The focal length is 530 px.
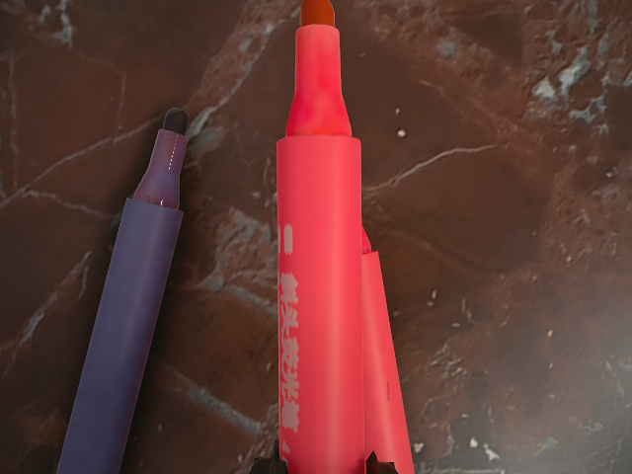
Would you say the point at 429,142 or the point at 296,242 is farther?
the point at 429,142

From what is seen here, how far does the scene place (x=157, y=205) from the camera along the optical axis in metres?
0.13

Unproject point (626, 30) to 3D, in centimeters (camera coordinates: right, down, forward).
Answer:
(8.8, -5.9, 15.0)

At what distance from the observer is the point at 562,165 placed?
0.15 metres

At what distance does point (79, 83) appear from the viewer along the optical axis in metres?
0.15

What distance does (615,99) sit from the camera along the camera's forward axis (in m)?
0.15

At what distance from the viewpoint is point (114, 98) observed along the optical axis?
0.15m

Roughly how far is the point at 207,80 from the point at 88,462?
10.4cm

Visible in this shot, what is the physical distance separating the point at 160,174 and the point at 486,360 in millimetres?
102

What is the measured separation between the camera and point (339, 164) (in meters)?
0.09

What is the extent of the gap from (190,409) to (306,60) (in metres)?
0.10

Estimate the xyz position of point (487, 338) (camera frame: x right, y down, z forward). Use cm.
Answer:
(4.8, 2.8, 14.8)

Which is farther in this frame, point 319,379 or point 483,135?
point 483,135

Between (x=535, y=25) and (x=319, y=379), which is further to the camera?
(x=535, y=25)

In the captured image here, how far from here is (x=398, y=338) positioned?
14.8 cm

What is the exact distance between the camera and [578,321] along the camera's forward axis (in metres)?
0.15

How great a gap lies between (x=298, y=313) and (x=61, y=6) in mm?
119
